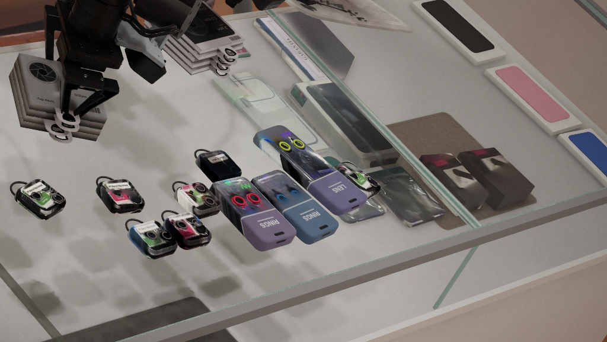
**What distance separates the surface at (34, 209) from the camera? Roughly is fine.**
2.1 m

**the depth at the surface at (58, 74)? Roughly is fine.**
2.3 m

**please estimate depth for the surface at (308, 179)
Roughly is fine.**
2.4 m

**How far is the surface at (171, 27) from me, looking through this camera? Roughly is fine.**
2.1 m

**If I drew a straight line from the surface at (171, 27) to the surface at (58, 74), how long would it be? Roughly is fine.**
0.2 m

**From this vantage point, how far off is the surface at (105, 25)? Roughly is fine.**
2.2 m

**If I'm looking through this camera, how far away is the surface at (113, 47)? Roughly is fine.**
2.2 m

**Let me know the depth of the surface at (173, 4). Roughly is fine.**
2.1 m

